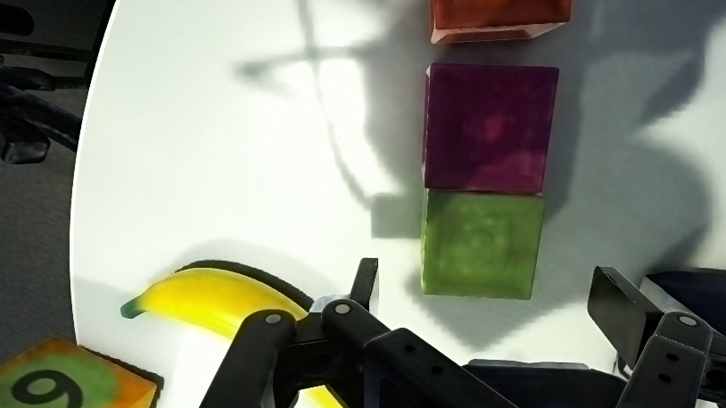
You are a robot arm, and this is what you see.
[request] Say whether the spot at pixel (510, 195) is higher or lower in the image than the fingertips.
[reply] In the image, the spot at pixel (510, 195) appears higher than the fingertips.
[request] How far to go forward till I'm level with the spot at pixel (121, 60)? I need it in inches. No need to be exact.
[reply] About 3 inches, forward only.
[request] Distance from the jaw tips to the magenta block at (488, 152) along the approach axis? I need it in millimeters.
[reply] 20 millimeters along the approach axis.
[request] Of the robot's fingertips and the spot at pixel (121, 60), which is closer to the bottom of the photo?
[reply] The robot's fingertips are nearer the bottom of the photo than the spot at pixel (121, 60).
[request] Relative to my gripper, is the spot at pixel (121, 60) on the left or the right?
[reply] Left, judging by the image.
